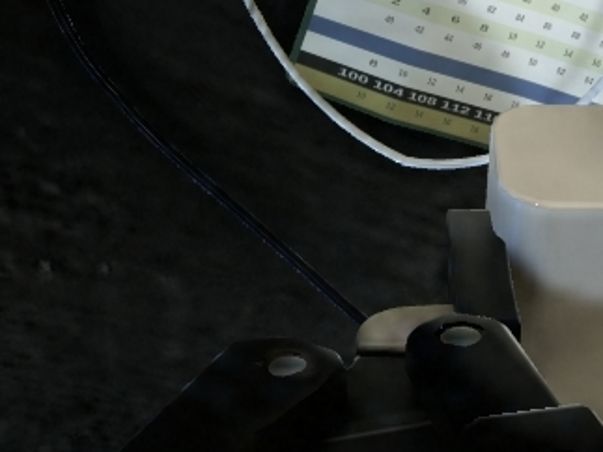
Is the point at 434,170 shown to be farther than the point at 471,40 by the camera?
Yes

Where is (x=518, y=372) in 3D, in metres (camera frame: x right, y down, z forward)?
(0.022, 0.015, 0.117)

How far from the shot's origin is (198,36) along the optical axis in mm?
336

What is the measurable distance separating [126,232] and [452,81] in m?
0.111

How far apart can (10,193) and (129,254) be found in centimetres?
4.0

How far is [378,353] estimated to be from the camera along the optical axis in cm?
13.5

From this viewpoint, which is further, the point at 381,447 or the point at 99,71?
the point at 99,71

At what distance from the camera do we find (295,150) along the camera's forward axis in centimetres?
34.7

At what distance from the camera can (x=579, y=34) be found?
1.051 ft

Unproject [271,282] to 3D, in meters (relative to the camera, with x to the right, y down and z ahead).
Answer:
(-0.009, 0.018, 0.366)

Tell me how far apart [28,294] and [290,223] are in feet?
0.285

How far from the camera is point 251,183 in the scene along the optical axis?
1.159 feet

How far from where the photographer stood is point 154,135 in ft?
1.084

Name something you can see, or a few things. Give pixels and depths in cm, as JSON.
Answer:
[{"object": "white cable", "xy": [295, 73], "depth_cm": 33.2}]

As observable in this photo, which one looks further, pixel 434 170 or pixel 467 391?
pixel 434 170

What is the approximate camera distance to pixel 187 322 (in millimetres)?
375

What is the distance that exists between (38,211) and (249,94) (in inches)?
3.01

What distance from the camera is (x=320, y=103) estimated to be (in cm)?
33.3
